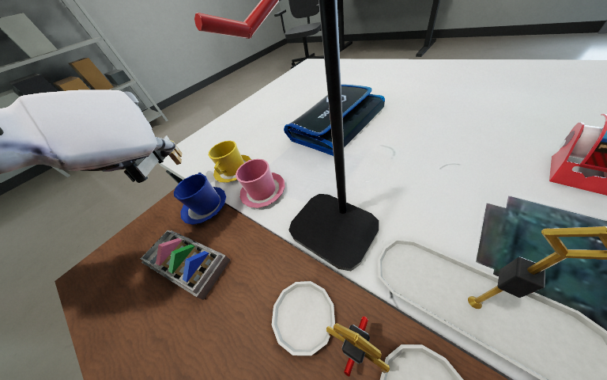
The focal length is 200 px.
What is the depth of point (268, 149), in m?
0.501
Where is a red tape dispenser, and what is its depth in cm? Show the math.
Location: (584, 136)
Endpoints: (578, 122), (578, 188)
Size in the image = 188 - 122 = 66 px
Real size ≈ 9.9 cm
Depth = focal length * real size / size in the image = 200 * 9.9 / 66 = 30.0 cm
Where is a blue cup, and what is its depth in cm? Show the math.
Location: (204, 195)
Endpoints: (183, 179), (213, 209)
Size in the image = sqrt((213 - 183)^2 + (209 - 179)^2) = 42 px
Real size ≈ 8.0 cm
Depth = focal length * real size / size in the image = 200 * 8.0 / 42 = 38.1 cm
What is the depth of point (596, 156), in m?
0.267
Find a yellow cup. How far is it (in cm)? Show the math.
Location: (229, 157)
Endpoints: (215, 164), (240, 152)
Size in the image = sqrt((240 - 215)^2 + (164 - 152)^2) = 28 px
Real size ≈ 5.8 cm
Depth = focal length * real size / size in the image = 200 * 5.8 / 28 = 41.4 cm
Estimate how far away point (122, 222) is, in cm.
153.7
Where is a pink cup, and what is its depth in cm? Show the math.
Location: (263, 187)
Endpoints: (245, 161), (270, 196)
Size in the image = sqrt((270 - 245)^2 + (196 - 161)^2) = 43 px
Real size ≈ 8.0 cm
Depth = focal length * real size / size in the image = 200 * 8.0 / 43 = 37.2 cm
